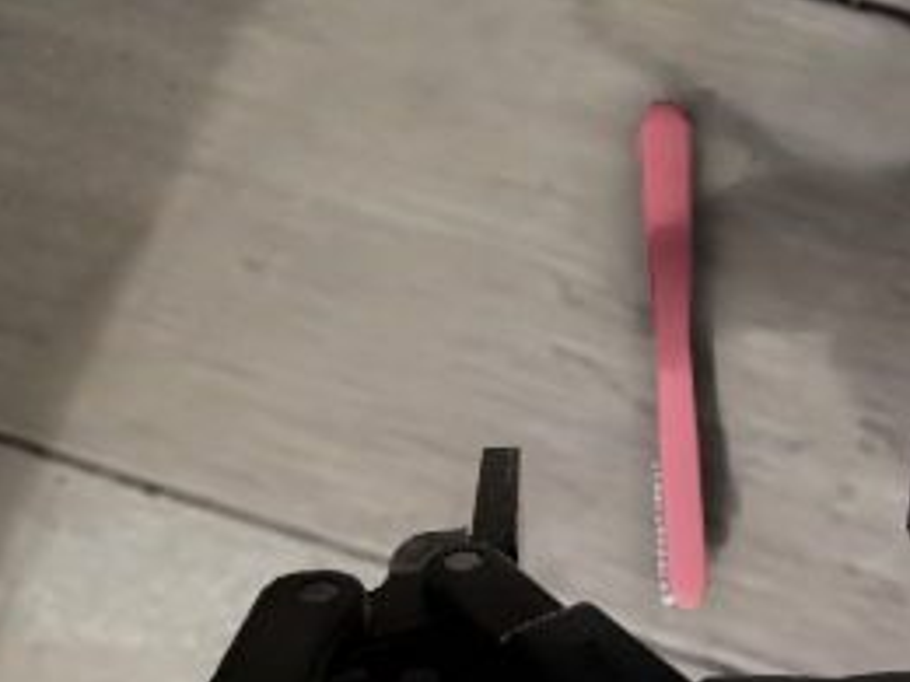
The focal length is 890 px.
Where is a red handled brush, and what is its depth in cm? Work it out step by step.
Position in the image: (677, 575)
Edge pixels: (663, 101), (680, 604)
Span in the image = sqrt((680 - 663)^2 + (604 - 101)^2) = 503 px
True span: about 12.8 cm
Depth = focal length * true span / span in the image = 890 * 12.8 / 503 = 22.6 cm
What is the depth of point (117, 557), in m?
0.242
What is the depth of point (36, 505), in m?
0.243
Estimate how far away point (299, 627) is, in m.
0.106
